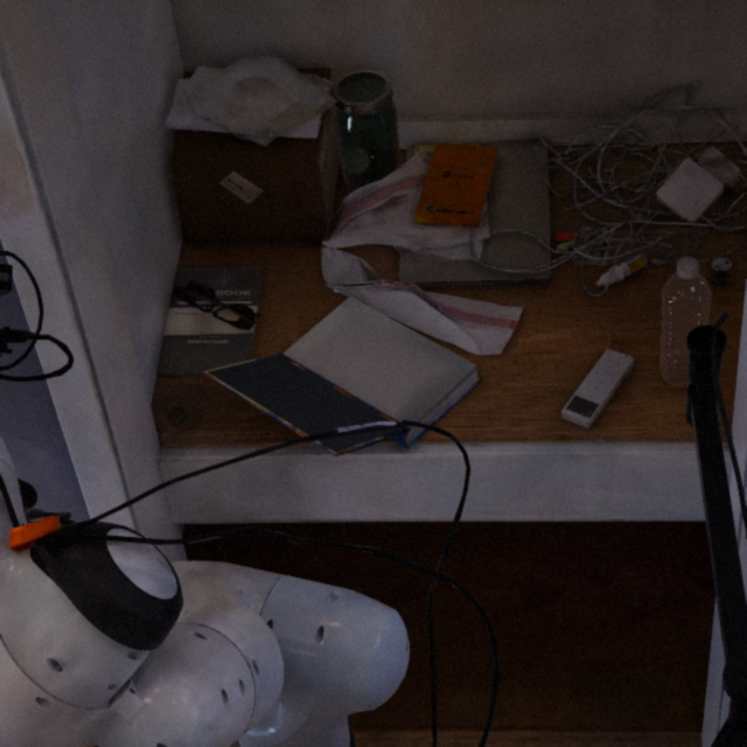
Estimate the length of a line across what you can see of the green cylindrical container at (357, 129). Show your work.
True size ~ 9.2 cm
Edges: (336, 132), (397, 124)
Size in pixels = sqrt((397 - 336)**2 + (132 - 124)**2) = 62 px
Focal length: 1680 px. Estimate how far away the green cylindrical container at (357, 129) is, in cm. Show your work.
Distance = focal length * true size / size in pixels = 1680 * 9.2 / 62 = 249.3 cm
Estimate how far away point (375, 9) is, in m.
2.45
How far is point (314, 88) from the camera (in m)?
2.45
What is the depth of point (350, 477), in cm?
223.7
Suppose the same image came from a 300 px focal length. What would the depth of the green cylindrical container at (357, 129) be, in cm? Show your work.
Distance = focal length * true size / size in pixels = 300 * 9.2 / 62 = 44.5 cm
